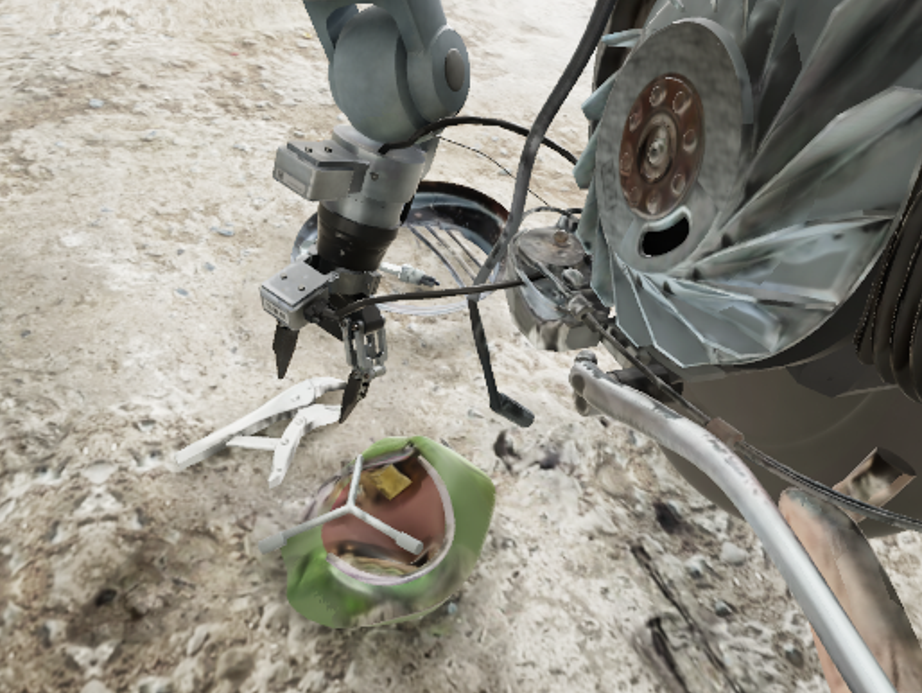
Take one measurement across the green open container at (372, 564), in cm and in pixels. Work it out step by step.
Real size ≈ 18.9 cm
Edge pixels: (320, 624), (466, 457)
Size in pixels = √((466 - 320)² + (624 - 457)²) = 222 px
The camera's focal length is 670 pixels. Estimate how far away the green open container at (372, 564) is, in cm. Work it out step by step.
Depth = focal length × real size / size in pixels = 670 × 18.9 / 222 = 57.0 cm
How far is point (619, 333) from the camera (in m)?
0.43
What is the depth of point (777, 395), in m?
0.54
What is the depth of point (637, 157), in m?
0.33
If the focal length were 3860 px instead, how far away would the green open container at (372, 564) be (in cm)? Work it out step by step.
Depth = focal length × real size / size in pixels = 3860 × 18.9 / 222 = 328.6 cm
